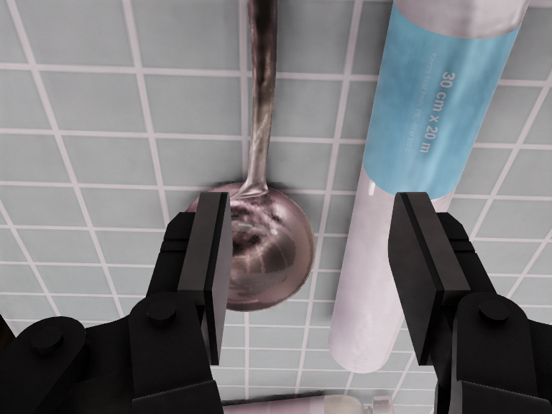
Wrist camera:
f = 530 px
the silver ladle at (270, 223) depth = 31.0 cm
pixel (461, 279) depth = 10.4 cm
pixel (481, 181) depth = 29.6 cm
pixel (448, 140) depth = 21.3 cm
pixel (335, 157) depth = 28.3 cm
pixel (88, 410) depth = 9.4 cm
